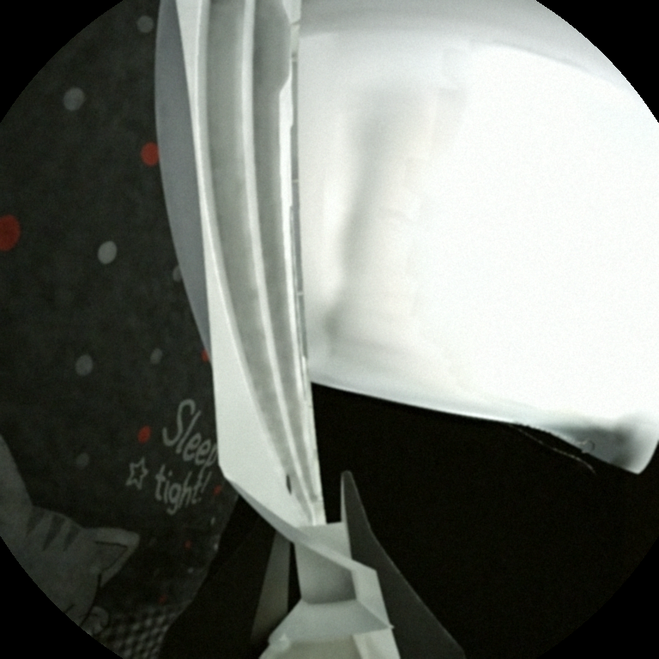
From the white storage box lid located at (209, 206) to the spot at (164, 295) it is 11.6 cm.
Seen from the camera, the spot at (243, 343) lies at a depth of 4.3 cm.
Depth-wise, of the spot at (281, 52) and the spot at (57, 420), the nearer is the spot at (281, 52).
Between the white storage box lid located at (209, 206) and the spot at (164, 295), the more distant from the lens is the spot at (164, 295).
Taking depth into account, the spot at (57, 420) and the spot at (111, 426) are 3.4 cm apart.
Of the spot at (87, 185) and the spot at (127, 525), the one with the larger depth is the spot at (127, 525).
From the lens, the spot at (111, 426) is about 9.4 cm away.
